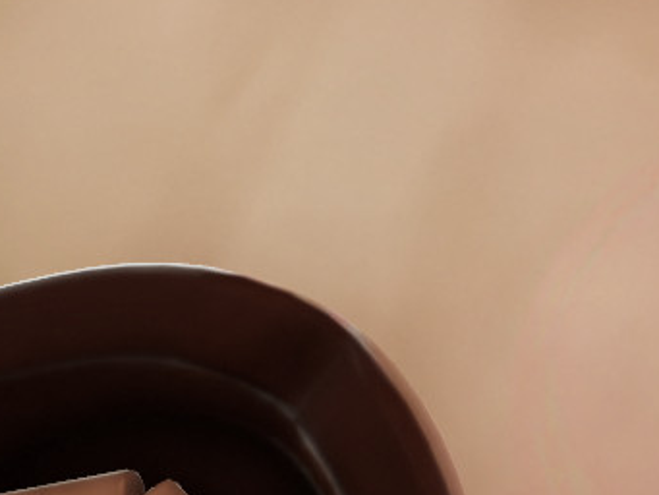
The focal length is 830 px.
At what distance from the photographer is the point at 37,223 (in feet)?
0.683

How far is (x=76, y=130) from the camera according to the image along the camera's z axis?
21.1 cm

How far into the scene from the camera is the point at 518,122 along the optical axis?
0.185 meters

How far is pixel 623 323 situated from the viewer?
0.564ft

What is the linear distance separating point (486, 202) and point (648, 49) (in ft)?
0.167

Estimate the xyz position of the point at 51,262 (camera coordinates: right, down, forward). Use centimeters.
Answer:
(-6.5, 0.3, 20.6)

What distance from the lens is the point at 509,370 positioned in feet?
0.577

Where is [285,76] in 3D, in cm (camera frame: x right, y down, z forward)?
(-0.9, -4.1, 20.0)

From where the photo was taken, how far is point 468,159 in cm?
18.6

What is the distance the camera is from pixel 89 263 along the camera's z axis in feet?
0.667

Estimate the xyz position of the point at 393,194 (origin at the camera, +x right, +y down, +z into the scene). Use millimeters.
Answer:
(16, -12, 189)

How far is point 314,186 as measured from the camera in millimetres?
194

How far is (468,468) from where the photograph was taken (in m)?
0.174
